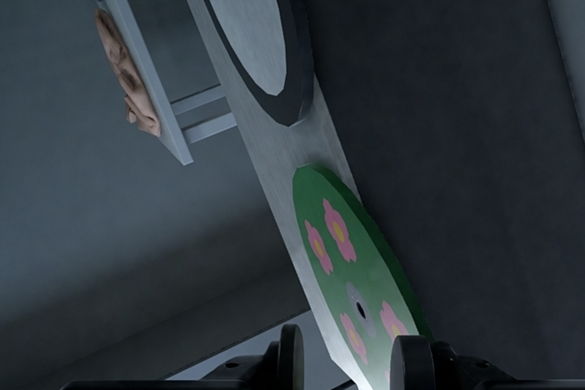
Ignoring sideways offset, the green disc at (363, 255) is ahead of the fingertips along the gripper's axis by 4 cm.
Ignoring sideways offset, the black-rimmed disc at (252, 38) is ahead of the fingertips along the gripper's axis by 7 cm.
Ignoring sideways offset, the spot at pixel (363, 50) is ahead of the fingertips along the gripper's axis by 5 cm.
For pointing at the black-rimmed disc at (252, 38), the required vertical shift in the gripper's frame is up.
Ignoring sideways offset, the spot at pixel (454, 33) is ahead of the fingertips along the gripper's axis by 6 cm.
